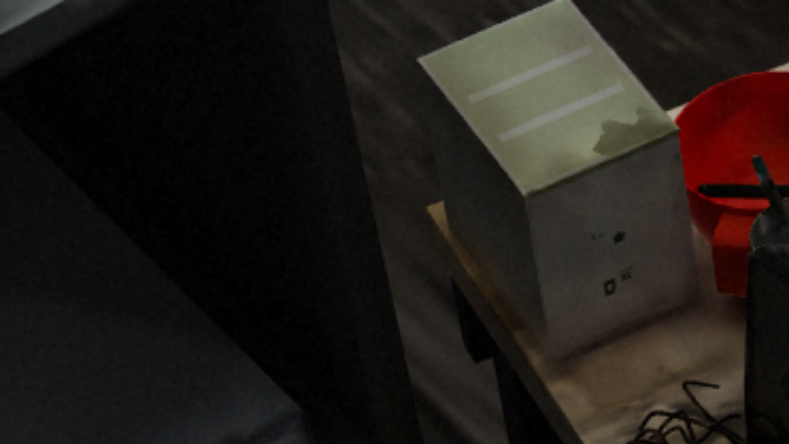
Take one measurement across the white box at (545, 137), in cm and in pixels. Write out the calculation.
True size: about 22.0 cm
Opposite edges: (496, 25), (630, 327)
Size in pixels = sqrt((630 - 496)^2 + (327 - 25)^2) = 330 px
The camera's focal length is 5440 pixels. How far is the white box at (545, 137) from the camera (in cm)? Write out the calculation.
Depth = focal length * true size / size in pixels = 5440 * 22.0 / 330 = 362.7 cm
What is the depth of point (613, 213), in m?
3.564
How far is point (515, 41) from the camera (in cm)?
361.7
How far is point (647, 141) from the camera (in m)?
3.538
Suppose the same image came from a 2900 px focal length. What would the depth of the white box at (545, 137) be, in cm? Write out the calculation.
Depth = focal length * true size / size in pixels = 2900 * 22.0 / 330 = 193.3 cm
